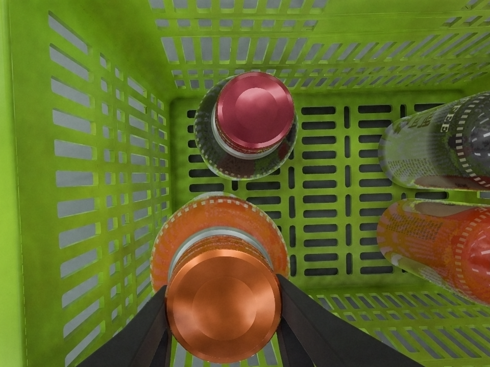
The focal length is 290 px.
side-to-side offset of the orange bottle @ [471, 270] from fingertips
15 centimeters to the right
